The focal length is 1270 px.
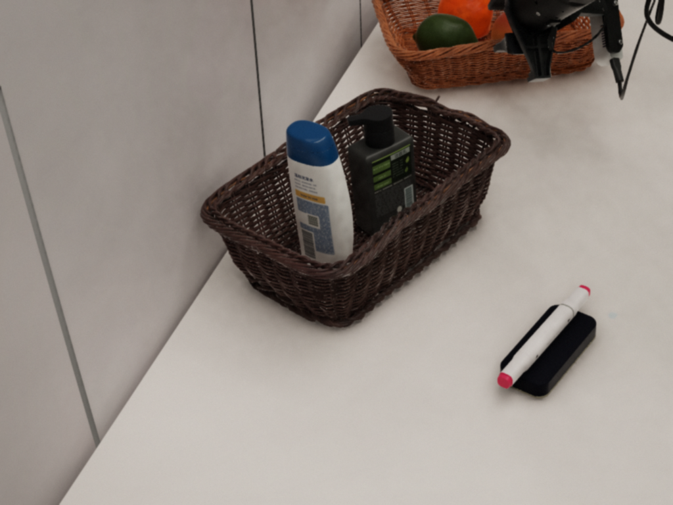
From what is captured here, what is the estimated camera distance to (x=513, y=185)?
4.677 feet

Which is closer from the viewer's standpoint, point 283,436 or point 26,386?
point 26,386

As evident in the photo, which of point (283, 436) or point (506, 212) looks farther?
point (506, 212)

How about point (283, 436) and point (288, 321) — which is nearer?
point (283, 436)

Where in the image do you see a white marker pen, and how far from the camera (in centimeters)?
(556, 327), 118.9 centimeters

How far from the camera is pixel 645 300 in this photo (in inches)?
49.57

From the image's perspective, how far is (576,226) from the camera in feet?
4.46

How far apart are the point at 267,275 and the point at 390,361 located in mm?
151

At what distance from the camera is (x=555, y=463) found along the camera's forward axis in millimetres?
1102

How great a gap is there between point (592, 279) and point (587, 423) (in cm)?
20.2

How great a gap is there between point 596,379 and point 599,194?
0.955 ft

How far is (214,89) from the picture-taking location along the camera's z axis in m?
1.26

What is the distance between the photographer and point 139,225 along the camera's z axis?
116.7 cm

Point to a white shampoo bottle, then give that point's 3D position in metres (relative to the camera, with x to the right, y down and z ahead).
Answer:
(331, 195), at (-0.005, -0.055, 1.231)

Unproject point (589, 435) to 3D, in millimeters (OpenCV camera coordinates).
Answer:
(225, 162, 1125)

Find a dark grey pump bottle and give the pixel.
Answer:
(371, 167)

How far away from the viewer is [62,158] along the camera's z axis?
1.02 metres

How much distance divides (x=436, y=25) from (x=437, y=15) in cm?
1.6

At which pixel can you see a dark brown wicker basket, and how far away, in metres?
[291,285], 1.238 metres

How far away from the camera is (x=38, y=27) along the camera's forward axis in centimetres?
95.4

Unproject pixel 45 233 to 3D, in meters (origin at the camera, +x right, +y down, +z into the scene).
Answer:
(-0.234, -0.016, 1.017)
